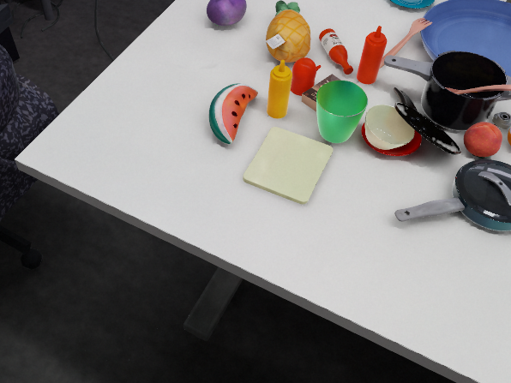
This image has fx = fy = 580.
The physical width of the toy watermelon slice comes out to 5.5 cm.
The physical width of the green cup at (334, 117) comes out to 7.2 cm.
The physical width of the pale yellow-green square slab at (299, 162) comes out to 10.4 cm.
